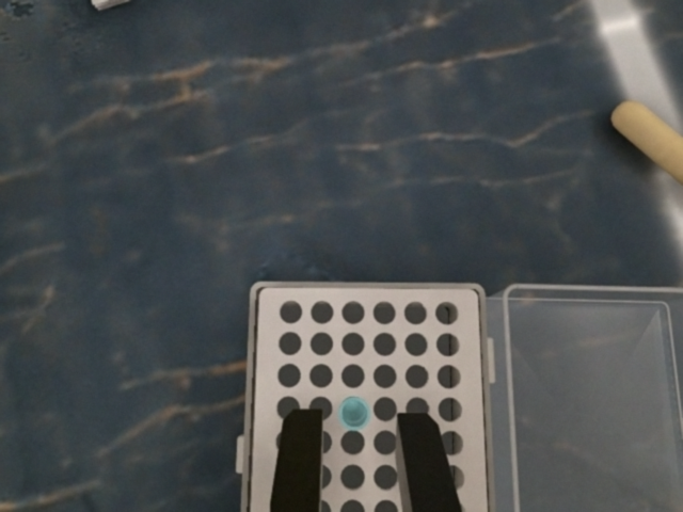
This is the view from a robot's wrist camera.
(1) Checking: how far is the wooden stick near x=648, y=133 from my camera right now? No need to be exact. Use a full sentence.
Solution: From the viewpoint of this photo, the wooden stick near x=648, y=133 is 24 centimeters away.
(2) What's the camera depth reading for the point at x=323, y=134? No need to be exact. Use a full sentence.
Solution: The point at x=323, y=134 lies at roughly 26 centimeters from the camera.
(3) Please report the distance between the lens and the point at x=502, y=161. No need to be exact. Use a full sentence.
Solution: In this image, the depth of the point at x=502, y=161 is roughly 25 centimeters.
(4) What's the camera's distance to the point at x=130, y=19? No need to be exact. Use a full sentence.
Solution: The point at x=130, y=19 has a depth from the camera of 27 centimeters.
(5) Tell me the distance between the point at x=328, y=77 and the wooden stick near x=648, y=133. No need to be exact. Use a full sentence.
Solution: Going straight from the point at x=328, y=77 to the wooden stick near x=648, y=133 covers 15 centimeters.
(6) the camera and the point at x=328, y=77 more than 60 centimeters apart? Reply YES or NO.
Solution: NO
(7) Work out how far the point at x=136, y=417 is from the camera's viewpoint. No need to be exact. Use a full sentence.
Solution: From the lens, the point at x=136, y=417 is about 23 centimeters away.
